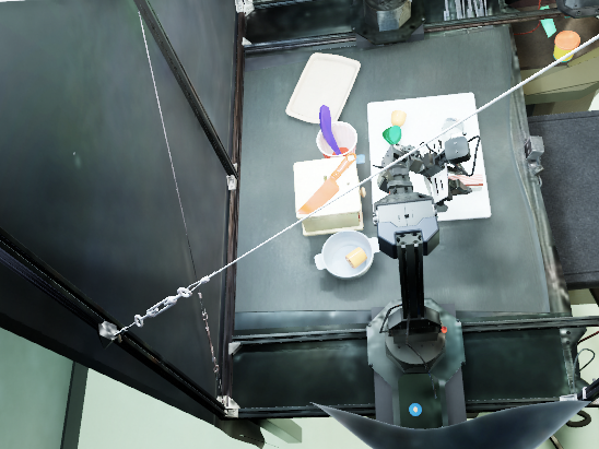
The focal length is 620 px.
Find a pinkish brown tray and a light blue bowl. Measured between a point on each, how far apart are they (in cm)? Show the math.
Pinkish brown tray: at (332, 85), depth: about 171.0 cm
Light blue bowl: at (330, 252), depth: about 149.7 cm
Difference in the image plane: about 45.5 cm
Depth difference = 171.0 - 149.7 = 21.3 cm
Straight-line distance = sqrt(difference in the image plane^2 + depth difference^2) = sqrt(45.5^2 + 21.3^2) = 50.2 cm
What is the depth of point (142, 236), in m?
1.041
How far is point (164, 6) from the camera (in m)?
1.233
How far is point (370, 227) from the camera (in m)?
1.520
